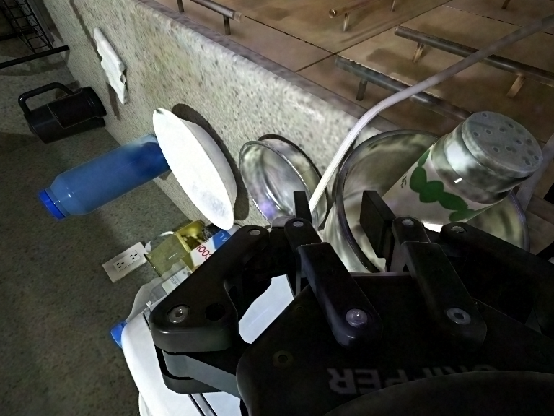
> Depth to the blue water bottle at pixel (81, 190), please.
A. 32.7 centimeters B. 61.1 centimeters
B. 61.1 centimeters
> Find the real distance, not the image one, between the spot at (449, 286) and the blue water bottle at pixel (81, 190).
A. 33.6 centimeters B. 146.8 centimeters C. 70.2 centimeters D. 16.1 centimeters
C. 70.2 centimeters
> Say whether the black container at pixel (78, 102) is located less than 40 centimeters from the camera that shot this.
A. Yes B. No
B. No
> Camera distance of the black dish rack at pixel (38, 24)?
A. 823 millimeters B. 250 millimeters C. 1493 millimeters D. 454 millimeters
A. 823 millimeters
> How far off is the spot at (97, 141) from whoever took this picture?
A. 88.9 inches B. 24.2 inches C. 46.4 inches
C. 46.4 inches
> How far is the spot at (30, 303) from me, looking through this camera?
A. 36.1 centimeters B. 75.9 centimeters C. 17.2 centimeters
B. 75.9 centimeters
